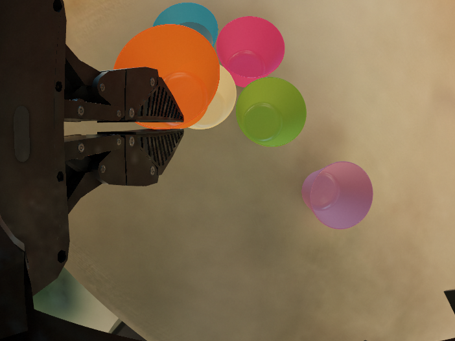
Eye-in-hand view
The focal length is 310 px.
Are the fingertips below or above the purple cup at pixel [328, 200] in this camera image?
In the camera image, the fingertips are above the purple cup at pixel [328, 200].
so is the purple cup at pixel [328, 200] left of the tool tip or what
No.
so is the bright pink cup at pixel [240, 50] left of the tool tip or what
No.
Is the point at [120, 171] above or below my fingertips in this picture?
The point at [120, 171] appears below the fingertips in the picture.
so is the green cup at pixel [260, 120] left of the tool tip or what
No.
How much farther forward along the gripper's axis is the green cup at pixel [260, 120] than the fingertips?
The green cup at pixel [260, 120] is 21.3 centimeters ahead.
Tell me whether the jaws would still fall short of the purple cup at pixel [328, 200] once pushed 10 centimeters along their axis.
Yes.
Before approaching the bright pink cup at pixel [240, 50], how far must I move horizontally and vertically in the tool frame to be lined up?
To line the gripper up with the bright pink cup at pixel [240, 50] in its own frame, it should move 1.4 centimeters right and 10.3 centimeters up.
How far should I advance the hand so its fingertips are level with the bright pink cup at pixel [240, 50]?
Looks like 21.8 centimeters.
